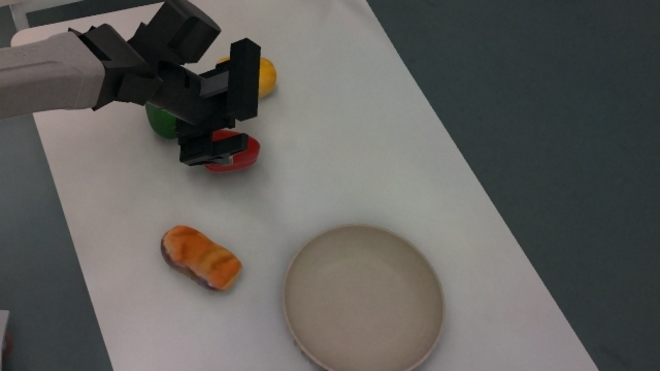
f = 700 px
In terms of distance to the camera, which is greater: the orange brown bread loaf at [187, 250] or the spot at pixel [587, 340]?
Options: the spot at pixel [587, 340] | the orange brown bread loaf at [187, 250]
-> the spot at pixel [587, 340]
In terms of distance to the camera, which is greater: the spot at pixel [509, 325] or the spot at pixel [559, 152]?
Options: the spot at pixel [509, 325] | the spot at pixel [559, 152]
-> the spot at pixel [559, 152]
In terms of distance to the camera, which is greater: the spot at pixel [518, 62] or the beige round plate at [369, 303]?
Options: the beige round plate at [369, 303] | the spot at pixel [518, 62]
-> the spot at pixel [518, 62]
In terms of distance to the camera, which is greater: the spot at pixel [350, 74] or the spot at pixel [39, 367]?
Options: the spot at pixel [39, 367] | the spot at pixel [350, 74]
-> the spot at pixel [39, 367]
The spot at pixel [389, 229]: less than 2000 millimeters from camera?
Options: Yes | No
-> Yes
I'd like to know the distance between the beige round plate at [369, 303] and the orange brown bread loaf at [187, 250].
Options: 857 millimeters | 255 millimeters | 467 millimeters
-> 255 millimeters
